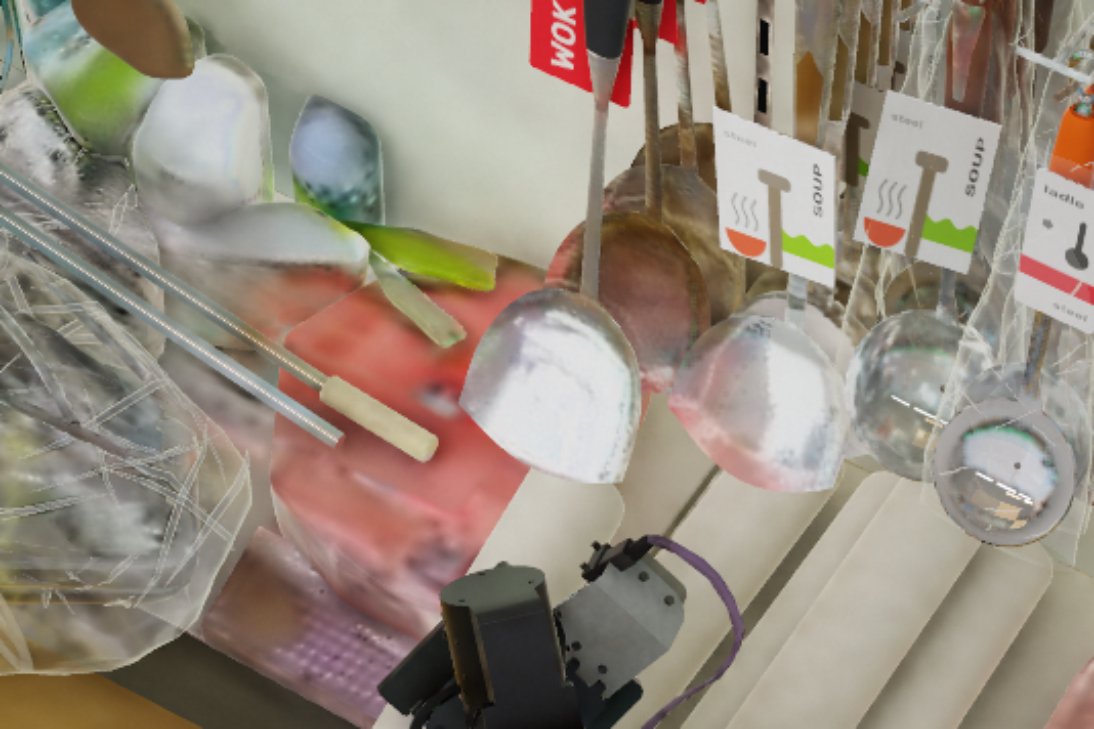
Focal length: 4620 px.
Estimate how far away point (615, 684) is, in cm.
252.5
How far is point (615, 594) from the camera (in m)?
2.498
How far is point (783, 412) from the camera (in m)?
2.387
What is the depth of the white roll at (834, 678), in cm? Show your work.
Real size ≈ 6.2 cm
Opposite edges: (784, 644), (871, 704)
Apparent size = √((871 - 784)² + (704 - 644)²) = 106 px
Depth = focal length · real size / apparent size = 4620 · 6.2 / 106 = 270.2 cm
